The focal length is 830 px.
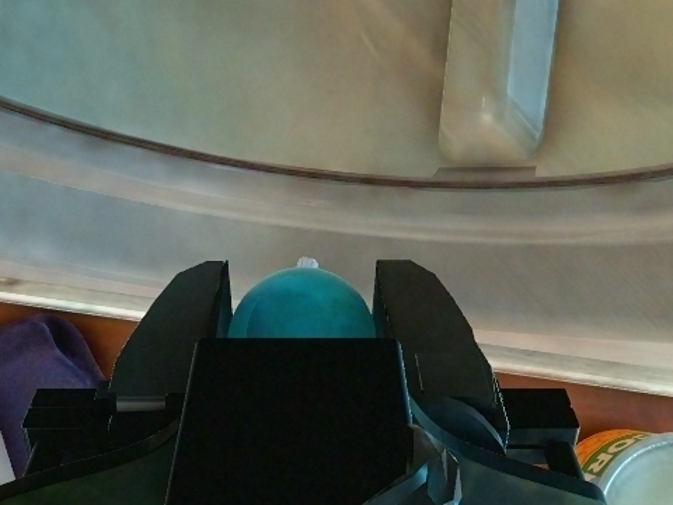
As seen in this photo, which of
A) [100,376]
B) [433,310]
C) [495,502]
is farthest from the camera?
[100,376]

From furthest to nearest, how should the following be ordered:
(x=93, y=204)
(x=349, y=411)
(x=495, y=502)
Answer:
(x=93, y=204) → (x=495, y=502) → (x=349, y=411)

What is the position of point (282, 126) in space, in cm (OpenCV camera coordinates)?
(-1.7, -4.0, 26.5)

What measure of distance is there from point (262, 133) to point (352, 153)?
1.15 inches

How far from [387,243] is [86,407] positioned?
0.457 feet

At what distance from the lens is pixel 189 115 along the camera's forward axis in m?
0.260

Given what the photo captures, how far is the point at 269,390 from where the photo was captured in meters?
0.103

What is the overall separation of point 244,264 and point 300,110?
5.3cm

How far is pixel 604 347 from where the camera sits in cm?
26.3

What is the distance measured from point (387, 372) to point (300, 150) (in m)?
0.166

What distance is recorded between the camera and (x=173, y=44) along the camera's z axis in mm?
259

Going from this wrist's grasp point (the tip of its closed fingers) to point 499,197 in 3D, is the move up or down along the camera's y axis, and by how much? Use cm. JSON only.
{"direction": "up", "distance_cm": 2.8}

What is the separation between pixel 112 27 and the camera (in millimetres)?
250

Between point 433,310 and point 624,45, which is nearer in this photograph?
point 433,310

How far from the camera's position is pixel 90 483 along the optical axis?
0.127 meters

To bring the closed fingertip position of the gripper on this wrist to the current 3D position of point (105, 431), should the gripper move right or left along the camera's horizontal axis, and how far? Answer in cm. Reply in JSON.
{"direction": "left", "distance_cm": 3.3}

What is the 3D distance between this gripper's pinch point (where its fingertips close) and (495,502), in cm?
7.2

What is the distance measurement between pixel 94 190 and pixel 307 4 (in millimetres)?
91

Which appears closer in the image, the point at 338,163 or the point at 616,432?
the point at 338,163

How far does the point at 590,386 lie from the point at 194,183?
7.86 inches

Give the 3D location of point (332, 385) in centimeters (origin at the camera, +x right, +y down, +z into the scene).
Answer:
(0.0, 1.7, 10.4)

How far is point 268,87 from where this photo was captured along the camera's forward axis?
266 millimetres

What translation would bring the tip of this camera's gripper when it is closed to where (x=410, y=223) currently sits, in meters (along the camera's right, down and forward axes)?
(0.030, -0.020, 0.069)

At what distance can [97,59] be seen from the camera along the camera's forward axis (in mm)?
248

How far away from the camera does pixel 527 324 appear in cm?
25.2

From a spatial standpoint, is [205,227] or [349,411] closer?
[349,411]

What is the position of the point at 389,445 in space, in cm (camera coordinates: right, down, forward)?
(0.6, 2.2, 9.6)
